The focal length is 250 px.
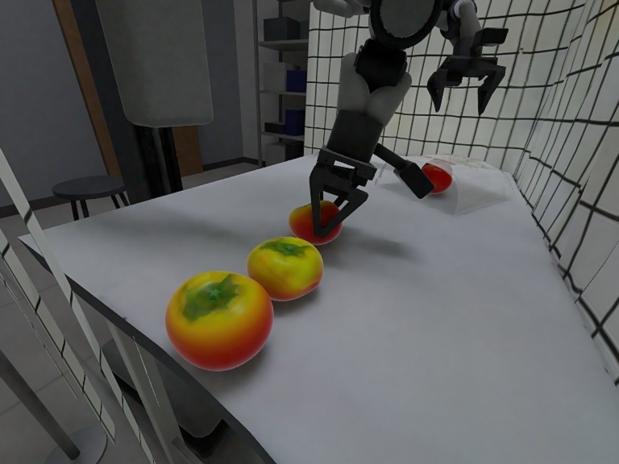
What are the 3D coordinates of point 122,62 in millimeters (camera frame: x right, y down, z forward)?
(-333, -303, 453)

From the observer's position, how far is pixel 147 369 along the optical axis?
474 mm

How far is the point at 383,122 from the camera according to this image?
0.928ft

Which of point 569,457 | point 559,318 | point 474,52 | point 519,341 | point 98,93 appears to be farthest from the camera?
point 98,93

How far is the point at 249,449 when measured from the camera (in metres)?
0.744

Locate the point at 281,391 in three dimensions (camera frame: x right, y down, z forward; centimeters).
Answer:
(-1.9, 11.1, 17.5)

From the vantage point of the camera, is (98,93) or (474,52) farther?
(98,93)

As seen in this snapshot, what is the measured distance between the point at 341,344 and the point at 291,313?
5.4cm

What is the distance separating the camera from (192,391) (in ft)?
2.274

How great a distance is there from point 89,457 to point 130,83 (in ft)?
3.163

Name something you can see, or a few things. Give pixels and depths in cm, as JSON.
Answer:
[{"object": "translucent bag", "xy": [475, 183], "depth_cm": 48.6}, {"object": "tomato", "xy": [276, 266], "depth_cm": 22.3}]

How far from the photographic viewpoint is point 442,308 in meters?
0.257

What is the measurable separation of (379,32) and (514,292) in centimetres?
30.9

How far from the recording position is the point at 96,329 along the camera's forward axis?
3.520 ft

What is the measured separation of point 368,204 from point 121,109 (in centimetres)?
57.7

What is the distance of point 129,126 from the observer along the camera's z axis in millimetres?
571

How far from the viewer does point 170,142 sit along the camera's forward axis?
0.646 m

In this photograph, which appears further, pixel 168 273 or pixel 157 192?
pixel 157 192
